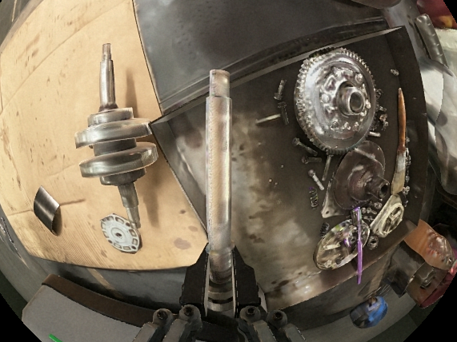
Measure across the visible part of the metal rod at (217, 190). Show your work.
Real size ~ 1.5 cm
Edges: (206, 190), (231, 190)
Size in the image = 231 - 206 = 25 px
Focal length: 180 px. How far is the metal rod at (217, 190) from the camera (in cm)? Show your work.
Depth = focal length * real size / size in the image = 180 * 1.5 / 25 = 10.8 cm
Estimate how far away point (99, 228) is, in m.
0.245
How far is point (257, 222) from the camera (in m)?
0.235
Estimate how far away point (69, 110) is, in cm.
20.2
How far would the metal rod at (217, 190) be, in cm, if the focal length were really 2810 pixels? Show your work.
Depth = focal length * real size / size in the image = 2810 * 1.5 / 25 = 168.6 cm
